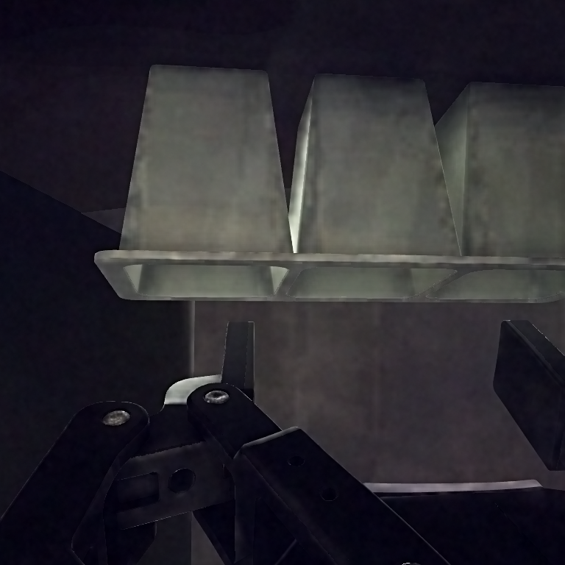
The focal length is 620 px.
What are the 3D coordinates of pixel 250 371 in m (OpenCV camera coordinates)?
(-0.007, 0.019, 0.134)

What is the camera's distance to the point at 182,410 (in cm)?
12.3

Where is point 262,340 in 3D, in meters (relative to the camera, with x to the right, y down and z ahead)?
(-0.012, 0.035, 0.371)

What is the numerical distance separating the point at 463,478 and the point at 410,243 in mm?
218

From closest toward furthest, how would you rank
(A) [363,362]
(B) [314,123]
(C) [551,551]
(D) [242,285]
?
(C) [551,551] → (B) [314,123] → (D) [242,285] → (A) [363,362]

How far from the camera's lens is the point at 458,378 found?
1.101 ft

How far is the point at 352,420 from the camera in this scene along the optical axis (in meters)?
0.347

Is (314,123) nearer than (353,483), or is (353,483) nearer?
(353,483)

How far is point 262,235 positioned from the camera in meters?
0.146

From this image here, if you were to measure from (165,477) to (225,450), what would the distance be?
18 mm

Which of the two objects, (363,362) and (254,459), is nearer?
(254,459)

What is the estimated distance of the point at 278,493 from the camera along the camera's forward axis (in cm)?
8.6

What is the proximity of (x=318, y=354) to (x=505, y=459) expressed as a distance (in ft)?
0.374

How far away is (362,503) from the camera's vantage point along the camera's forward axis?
0.083 metres

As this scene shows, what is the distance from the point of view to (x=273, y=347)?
0.369m

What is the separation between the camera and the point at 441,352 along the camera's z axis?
0.341m

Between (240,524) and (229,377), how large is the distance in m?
0.036
